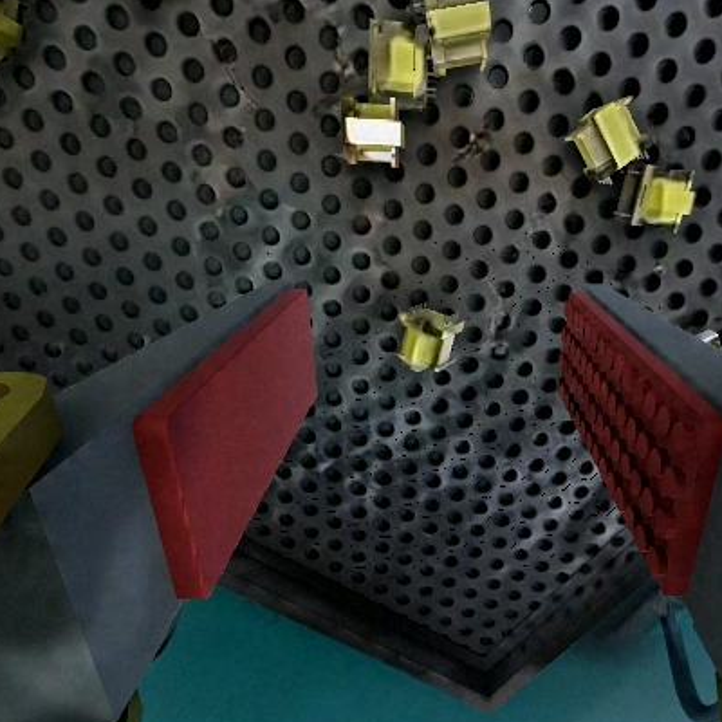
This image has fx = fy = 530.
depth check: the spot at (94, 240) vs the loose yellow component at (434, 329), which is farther The farther one is the spot at (94, 240).
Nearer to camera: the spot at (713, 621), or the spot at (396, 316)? The spot at (713, 621) is nearer.
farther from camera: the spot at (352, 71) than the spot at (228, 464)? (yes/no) Yes
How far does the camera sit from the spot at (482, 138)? The depth is 5.7 inches.
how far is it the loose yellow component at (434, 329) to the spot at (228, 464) They're about 3.6 inches apart.
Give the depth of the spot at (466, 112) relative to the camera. I'd estimate 5.6 inches.
